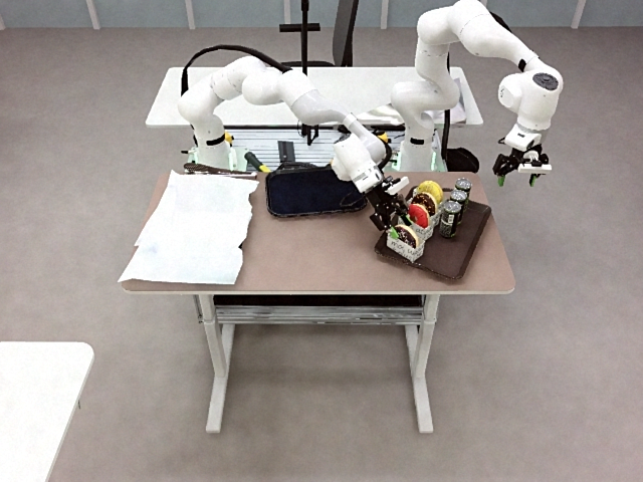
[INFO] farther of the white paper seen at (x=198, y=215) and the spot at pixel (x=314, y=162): the spot at pixel (x=314, y=162)
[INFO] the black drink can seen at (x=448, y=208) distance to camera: 1.78m
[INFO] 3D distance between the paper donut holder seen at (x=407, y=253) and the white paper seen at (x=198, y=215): 0.71m
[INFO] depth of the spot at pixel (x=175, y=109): 2.77m
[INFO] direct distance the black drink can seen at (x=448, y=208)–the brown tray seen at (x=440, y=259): 0.16m
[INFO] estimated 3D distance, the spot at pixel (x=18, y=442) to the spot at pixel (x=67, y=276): 1.73m
